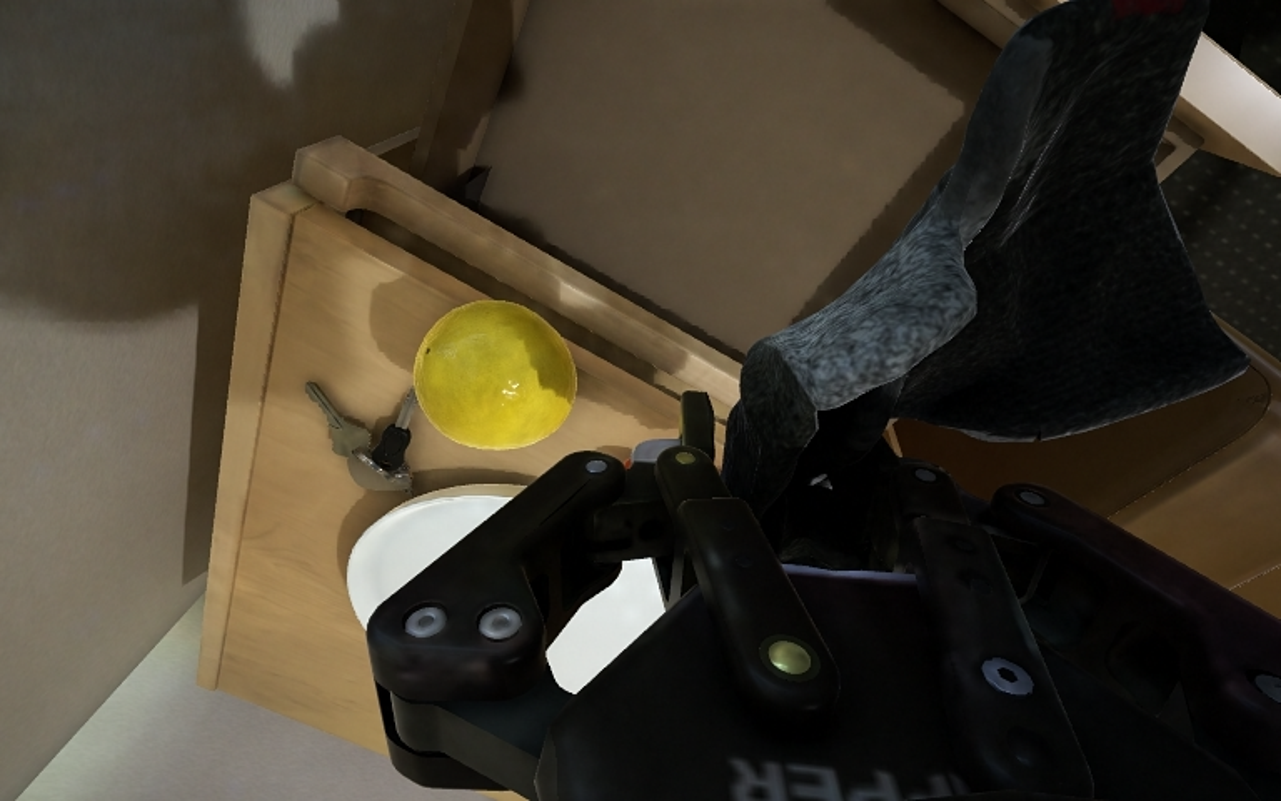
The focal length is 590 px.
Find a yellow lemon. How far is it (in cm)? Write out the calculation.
Pixel: (516, 397)
Edges: (413, 375), (576, 375)
Span in pixels = 576 − 413 = 163 px
Real span ≈ 6.7 cm
Depth = focal length × real span ÷ span in pixels = 590 × 6.7 ÷ 163 = 24.3 cm
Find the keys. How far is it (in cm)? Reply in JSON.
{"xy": [344, 429], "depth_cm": 33.0}
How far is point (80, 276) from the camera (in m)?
0.332
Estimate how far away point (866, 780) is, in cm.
6.3
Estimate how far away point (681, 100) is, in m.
0.373
